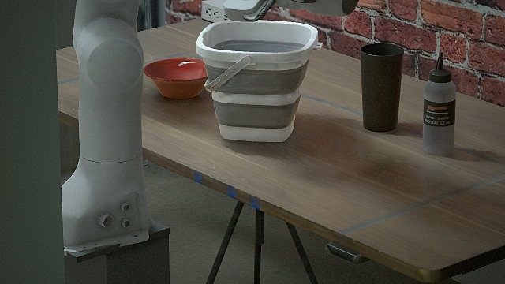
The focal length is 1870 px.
true width of the black cup near (380, 72) (m) ... 0.08
the squeeze bottle near (439, 99) length (m) ... 0.15
the squeeze bottle near (439, 99) width (real) (m) ... 0.06
the black cup near (380, 72) len (m) ... 0.18
